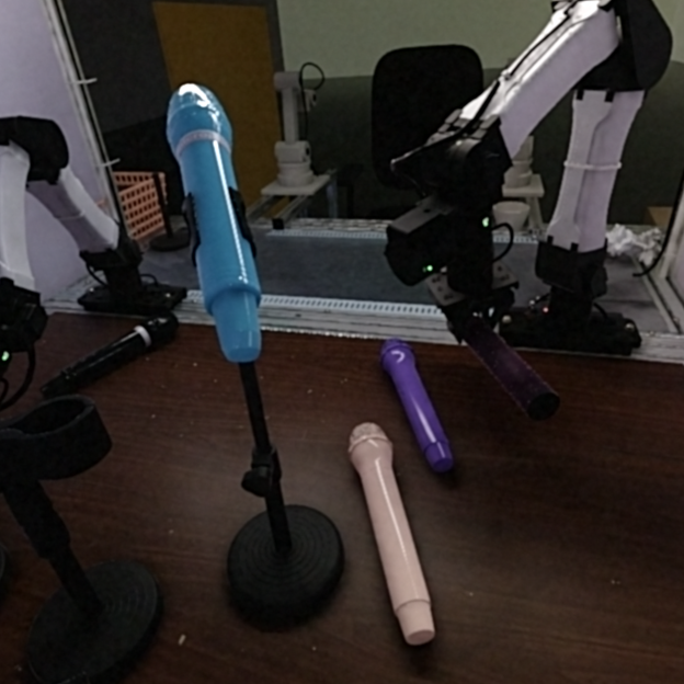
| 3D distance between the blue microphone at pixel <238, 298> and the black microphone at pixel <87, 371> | 60 cm |
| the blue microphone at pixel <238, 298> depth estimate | 27 cm |
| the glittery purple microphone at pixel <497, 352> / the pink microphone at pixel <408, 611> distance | 31 cm |
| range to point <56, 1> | 97 cm |
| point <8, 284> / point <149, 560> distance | 34 cm |
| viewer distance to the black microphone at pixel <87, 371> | 76 cm |
